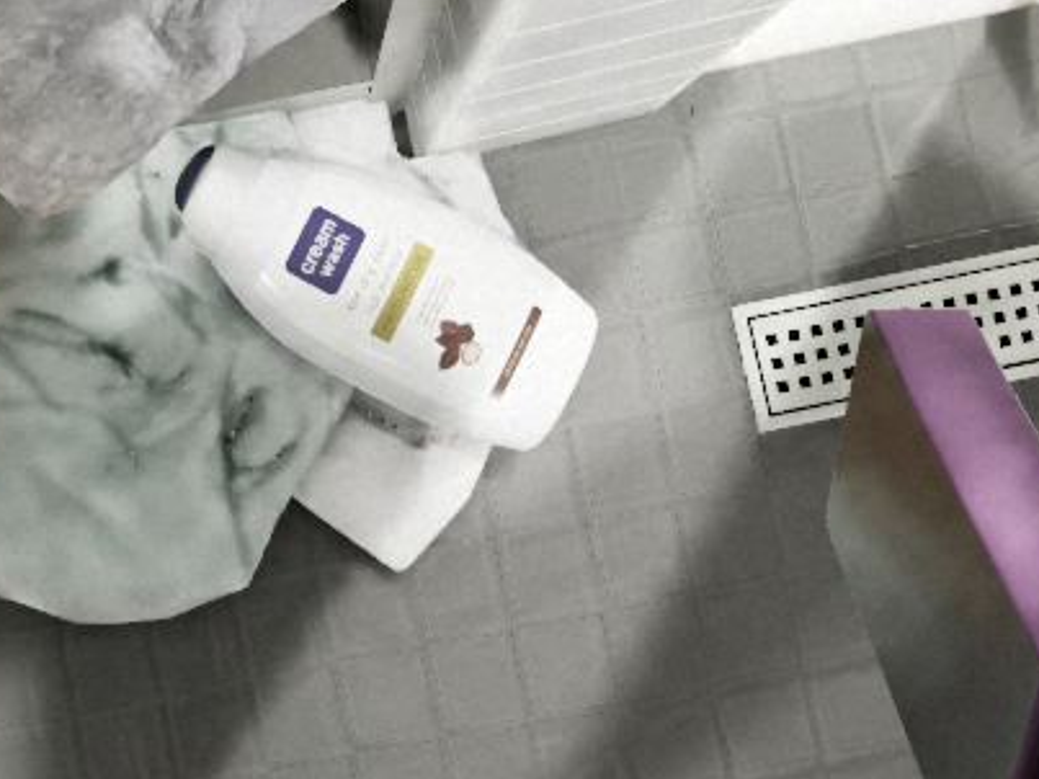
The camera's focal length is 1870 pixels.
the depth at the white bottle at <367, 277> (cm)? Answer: 95.0 cm
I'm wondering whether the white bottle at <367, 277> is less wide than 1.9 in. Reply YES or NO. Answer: NO
